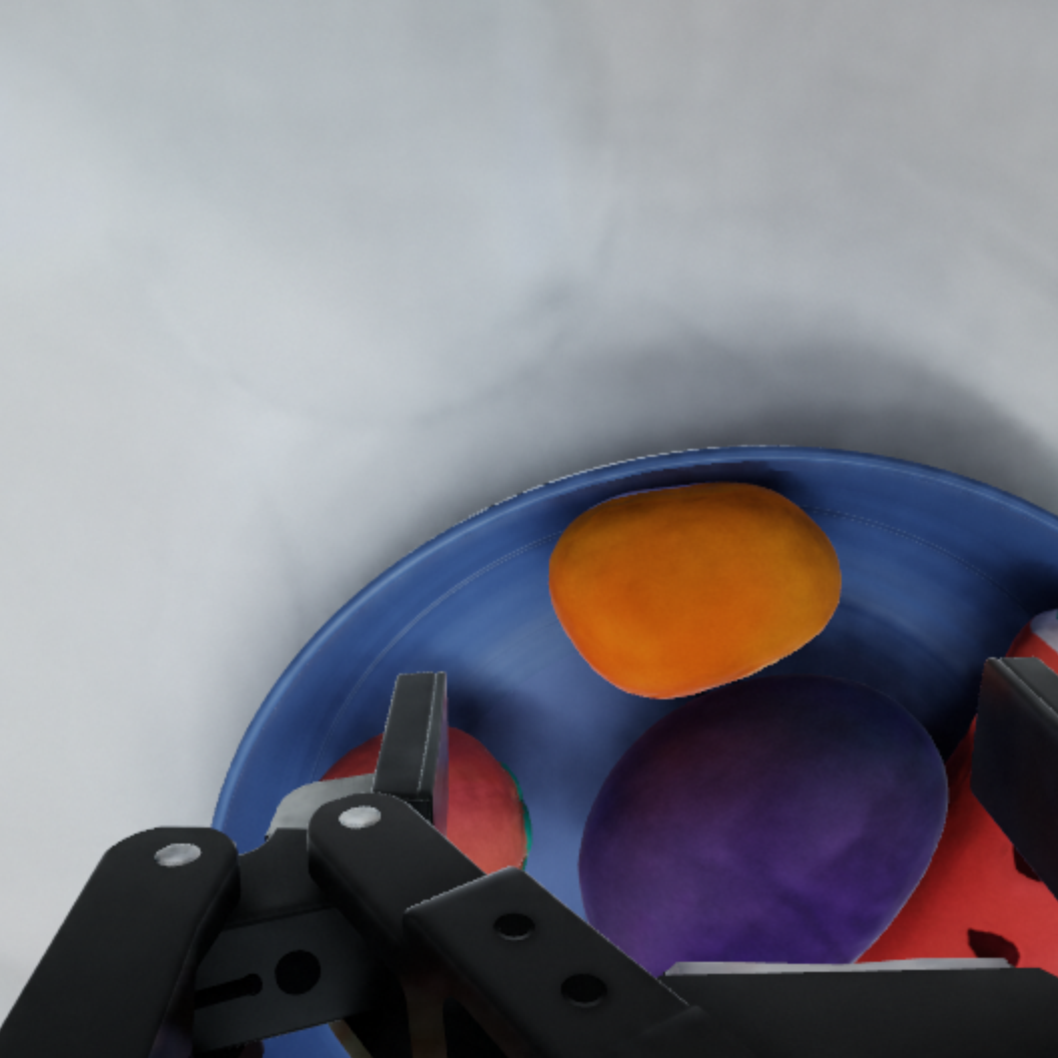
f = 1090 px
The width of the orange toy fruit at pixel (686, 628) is 6 cm.
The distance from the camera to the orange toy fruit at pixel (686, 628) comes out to 21 cm.
